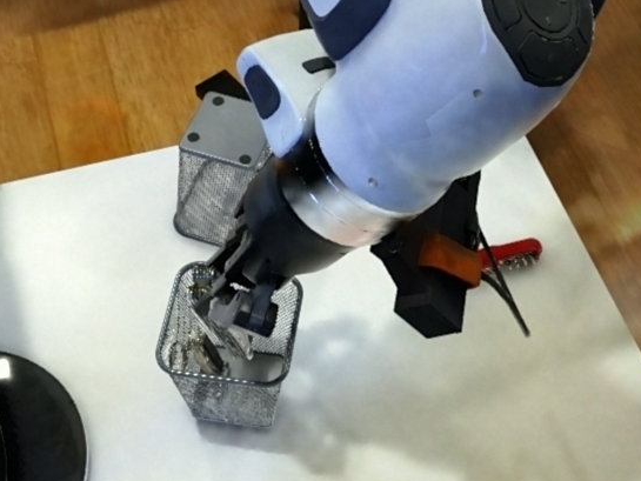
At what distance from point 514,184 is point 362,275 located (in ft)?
0.589

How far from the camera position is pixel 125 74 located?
6.643 ft

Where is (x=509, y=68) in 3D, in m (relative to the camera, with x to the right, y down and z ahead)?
(0.081, -0.073, 0.429)

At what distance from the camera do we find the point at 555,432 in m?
0.792

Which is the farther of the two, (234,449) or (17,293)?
(17,293)

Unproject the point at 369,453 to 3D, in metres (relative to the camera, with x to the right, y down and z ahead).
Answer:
(0.039, 0.170, 0.778)

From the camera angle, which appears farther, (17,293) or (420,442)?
(17,293)

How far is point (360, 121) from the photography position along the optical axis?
49.0 centimetres

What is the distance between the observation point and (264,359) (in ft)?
2.699

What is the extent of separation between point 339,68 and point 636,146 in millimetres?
1548

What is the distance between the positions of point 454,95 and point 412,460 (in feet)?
1.343

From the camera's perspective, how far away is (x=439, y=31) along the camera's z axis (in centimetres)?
43.8

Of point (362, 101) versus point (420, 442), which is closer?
point (362, 101)

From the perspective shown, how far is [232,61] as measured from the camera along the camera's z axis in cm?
205.0

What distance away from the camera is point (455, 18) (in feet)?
1.416

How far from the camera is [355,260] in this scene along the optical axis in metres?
0.885

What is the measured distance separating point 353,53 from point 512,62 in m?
0.095

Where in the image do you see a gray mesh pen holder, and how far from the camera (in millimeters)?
(249, 382), 691 millimeters
